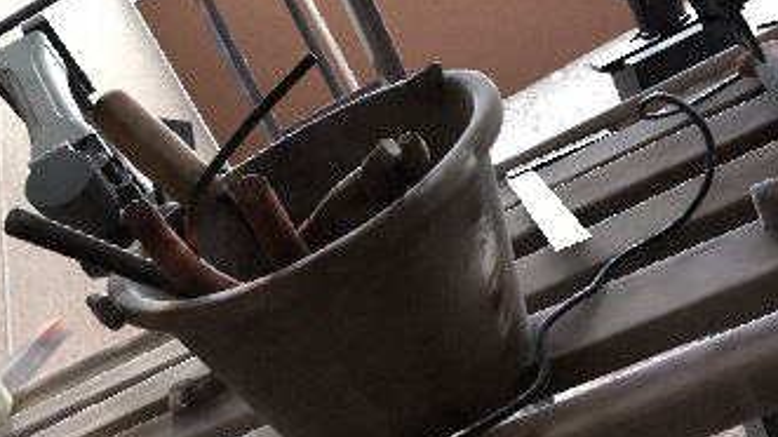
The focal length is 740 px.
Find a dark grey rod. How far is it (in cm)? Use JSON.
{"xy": [121, 259], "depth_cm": 39.2}
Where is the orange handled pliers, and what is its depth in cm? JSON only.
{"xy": [163, 238], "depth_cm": 29.6}
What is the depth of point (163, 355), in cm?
80.8
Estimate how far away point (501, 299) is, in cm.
39.1
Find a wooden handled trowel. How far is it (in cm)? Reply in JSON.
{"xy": [182, 165], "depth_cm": 48.5}
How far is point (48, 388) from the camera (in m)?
0.920
